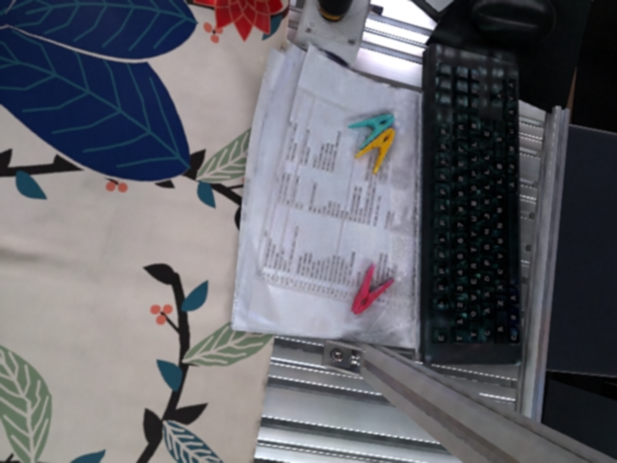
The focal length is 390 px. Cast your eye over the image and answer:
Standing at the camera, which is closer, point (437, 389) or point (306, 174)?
point (437, 389)

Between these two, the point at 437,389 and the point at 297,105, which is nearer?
the point at 437,389

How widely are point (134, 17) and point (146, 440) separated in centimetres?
44.0

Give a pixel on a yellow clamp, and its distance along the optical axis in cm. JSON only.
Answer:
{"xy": [377, 141], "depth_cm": 43.8}

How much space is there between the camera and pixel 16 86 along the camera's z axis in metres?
0.399

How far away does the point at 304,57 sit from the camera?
0.413 meters

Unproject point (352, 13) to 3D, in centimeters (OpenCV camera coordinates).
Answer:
(4.7, -23.1, 41.4)

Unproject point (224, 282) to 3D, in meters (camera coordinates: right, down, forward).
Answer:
(-0.088, 0.053, 0.407)

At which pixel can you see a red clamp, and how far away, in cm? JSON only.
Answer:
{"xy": [379, 290], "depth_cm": 41.7}

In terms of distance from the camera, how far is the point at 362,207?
0.434 metres

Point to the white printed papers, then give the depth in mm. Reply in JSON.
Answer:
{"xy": [280, 78], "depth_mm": 406}

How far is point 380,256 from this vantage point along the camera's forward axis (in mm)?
430

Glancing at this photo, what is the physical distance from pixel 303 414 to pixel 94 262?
26.1cm

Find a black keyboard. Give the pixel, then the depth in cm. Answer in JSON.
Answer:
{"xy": [470, 89], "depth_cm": 45.7}

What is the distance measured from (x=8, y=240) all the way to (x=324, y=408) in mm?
356

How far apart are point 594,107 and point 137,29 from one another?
157.2 cm

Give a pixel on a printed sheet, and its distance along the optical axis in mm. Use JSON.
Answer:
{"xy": [353, 229], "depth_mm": 429}

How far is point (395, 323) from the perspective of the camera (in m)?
0.423

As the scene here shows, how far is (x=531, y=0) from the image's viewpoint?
1.494 feet

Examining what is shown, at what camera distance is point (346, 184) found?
433 millimetres

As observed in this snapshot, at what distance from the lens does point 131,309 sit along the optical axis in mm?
387

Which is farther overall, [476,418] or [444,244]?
[444,244]
